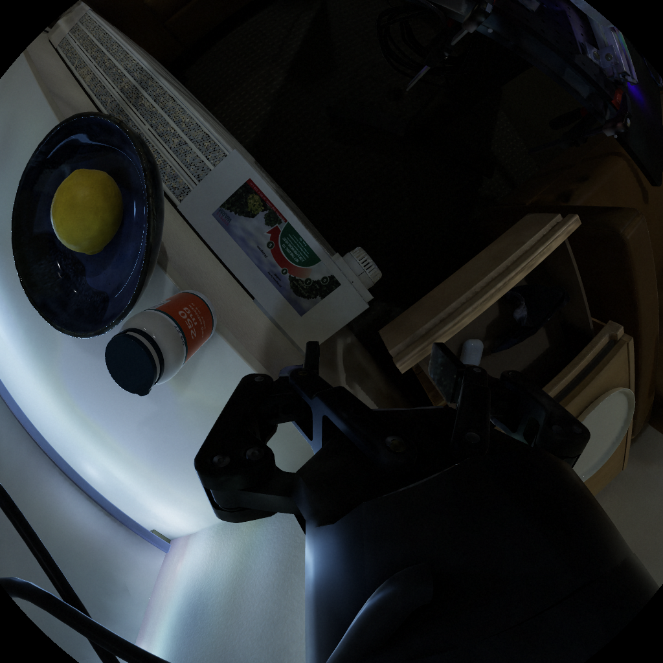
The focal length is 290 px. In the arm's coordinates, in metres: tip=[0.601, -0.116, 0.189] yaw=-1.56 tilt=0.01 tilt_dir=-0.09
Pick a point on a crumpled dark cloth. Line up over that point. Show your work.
Crumpled dark cloth: at (532, 316)
Going straight down, the gripper lands at: (345, 284)
Error right in the picture ≈ 0.335 m
Error up in the picture ≈ -0.036 m
Picture right, in the arm's axes = (cos(yaw), sin(yaw)) = (cos(-1.56), sin(-1.56)) = (0.011, -1.000)
Picture up, in the arm's axes = (-sin(yaw), cos(yaw)) = (1.000, 0.011)
Move = error right × picture right + error up × picture up = 0.335 × (0.011, -1.000) + (-0.036) × (1.000, 0.011) = (-0.032, -0.335) m
Target = tip + move = (0.601, -0.116) + (-0.032, -0.335) = (0.569, -0.451) m
Length of the move = √((-0.032)² + (-0.335)²) = 0.337 m
Lined up before the move (within 0.02 m)? 0.337 ≥ 0.02, so no
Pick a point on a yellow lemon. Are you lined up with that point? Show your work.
Yellow lemon: at (85, 199)
Going straight down, the gripper lands at: (345, 284)
Error right in the picture ≈ -0.212 m
Error up in the picture ≈ 0.110 m
Picture right, in the arm's axes = (cos(yaw), sin(yaw)) = (cos(-1.56), sin(-1.56)) = (0.011, -1.000)
Picture up, in the arm's axes = (-sin(yaw), cos(yaw)) = (1.000, 0.011)
Move = error right × picture right + error up × picture up = -0.212 × (0.011, -1.000) + 0.110 × (1.000, 0.011) = (0.108, 0.213) m
Target = tip + move = (0.601, -0.116) + (0.108, 0.213) = (0.709, 0.097) m
Length of the move = √(0.108² + 0.213²) = 0.239 m
Lined up (within 0.02 m)? 0.239 ≥ 0.02, so no
